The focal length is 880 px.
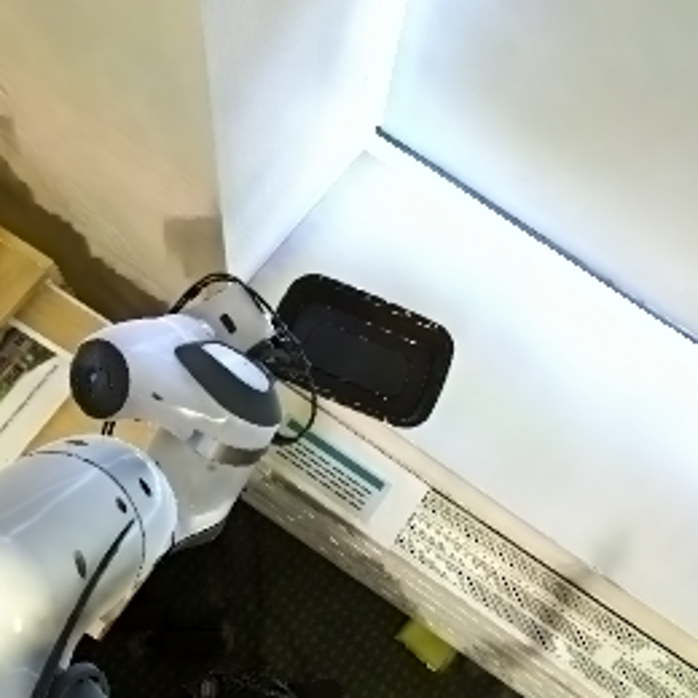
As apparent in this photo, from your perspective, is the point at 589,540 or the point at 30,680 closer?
the point at 30,680

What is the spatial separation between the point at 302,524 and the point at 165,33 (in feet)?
3.314

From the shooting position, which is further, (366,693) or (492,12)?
(366,693)

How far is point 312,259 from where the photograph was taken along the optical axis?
1.324m

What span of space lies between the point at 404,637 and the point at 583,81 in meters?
1.265

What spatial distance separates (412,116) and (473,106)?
126mm

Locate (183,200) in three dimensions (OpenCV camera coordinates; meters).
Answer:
(-0.196, -0.179, 1.091)

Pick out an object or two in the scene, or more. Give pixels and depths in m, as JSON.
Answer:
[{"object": "black container", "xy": [377, 336], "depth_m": 1.135}]

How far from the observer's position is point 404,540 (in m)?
1.352

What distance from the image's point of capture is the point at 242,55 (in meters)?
0.859

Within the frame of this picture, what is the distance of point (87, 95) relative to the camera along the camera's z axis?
102.3cm

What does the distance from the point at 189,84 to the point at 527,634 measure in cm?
92.6

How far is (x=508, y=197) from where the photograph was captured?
1.287 m

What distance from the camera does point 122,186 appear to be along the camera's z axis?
3.877 ft

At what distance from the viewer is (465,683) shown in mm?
1864

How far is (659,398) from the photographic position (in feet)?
4.227

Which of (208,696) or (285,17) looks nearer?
(285,17)

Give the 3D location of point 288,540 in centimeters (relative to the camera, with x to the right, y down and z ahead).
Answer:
(-12.8, 42.3, 194.1)
